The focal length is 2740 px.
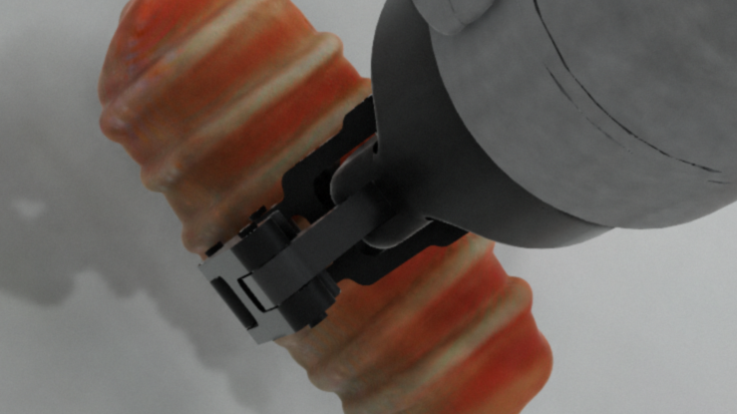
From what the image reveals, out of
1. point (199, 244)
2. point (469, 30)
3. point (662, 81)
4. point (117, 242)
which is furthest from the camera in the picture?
point (117, 242)

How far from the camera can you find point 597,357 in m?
0.807

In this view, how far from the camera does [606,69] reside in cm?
51.1

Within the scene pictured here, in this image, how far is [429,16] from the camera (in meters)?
0.552

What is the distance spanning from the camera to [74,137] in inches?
30.08

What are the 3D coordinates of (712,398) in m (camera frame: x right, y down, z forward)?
(0.103, 0.057, 0.818)

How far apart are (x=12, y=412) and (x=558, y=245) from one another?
19.5 centimetres

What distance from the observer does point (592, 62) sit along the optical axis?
51.2cm

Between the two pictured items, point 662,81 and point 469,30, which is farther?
point 469,30

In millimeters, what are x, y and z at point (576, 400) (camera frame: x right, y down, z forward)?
(61, 57, 801)

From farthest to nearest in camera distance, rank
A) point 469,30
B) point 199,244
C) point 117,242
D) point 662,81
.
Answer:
point 117,242, point 199,244, point 469,30, point 662,81

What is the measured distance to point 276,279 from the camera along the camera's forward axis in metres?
0.612

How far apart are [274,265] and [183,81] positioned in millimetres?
102

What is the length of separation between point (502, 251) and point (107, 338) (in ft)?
0.407

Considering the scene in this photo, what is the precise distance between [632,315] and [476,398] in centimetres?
12.1

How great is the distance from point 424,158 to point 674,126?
0.090 metres

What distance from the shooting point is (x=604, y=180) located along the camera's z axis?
541 mm

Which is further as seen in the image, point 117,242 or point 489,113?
point 117,242

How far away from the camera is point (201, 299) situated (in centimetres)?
76.6

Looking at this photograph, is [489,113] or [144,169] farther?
[144,169]

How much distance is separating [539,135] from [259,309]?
11.7 centimetres

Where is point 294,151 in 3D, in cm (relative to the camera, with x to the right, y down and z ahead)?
(-1.9, -1.4, 70.1)

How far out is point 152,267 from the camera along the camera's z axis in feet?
2.503
